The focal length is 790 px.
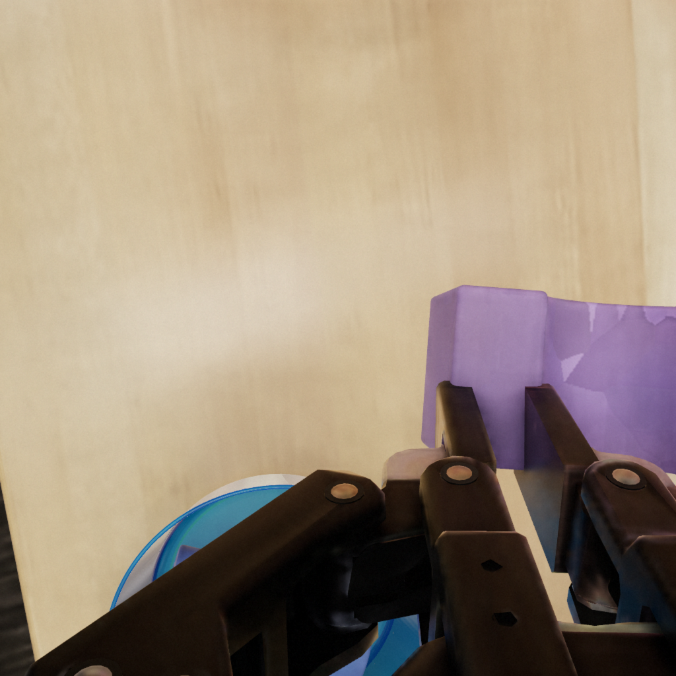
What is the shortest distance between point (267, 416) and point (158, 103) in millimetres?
124

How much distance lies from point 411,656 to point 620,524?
37mm

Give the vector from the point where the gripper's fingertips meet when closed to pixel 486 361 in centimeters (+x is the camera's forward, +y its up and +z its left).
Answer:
(-0.7, 1.3, 0.2)

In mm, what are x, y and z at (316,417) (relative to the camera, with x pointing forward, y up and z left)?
(312, -31, 8)

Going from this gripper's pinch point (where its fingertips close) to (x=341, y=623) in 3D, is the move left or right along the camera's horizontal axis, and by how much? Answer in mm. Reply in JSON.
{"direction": "left", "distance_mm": 32}

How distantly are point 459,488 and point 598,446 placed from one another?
0.07 m

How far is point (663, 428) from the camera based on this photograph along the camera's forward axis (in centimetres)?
17.6

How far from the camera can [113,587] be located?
314 mm

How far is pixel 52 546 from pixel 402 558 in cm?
23.1

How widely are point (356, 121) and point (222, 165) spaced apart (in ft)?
0.17

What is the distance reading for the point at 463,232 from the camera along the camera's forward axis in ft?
1.01

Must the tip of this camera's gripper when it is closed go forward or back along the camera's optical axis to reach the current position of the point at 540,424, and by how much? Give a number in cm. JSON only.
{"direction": "back", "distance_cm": 2.1}

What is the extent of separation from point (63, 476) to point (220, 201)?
122 millimetres

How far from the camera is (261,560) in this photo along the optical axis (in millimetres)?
102

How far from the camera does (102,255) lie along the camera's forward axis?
0.964 feet

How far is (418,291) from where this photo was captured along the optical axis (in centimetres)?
30.8

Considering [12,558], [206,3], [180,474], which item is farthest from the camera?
[12,558]

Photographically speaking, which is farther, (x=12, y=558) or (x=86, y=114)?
(x=12, y=558)

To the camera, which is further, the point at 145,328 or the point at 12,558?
the point at 12,558

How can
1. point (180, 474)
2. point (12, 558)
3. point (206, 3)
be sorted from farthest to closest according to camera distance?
point (12, 558)
point (180, 474)
point (206, 3)

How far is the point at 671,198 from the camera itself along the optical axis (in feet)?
1.03

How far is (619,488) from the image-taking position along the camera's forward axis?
0.12 m

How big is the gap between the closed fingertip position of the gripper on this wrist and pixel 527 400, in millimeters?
12

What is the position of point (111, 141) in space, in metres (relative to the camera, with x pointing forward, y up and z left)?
(0.288, 0.072, 0.083)

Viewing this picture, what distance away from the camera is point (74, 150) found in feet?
0.94

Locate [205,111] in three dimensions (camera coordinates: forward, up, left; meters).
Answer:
(0.290, 0.083, 0.049)

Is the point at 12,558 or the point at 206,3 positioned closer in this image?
the point at 206,3
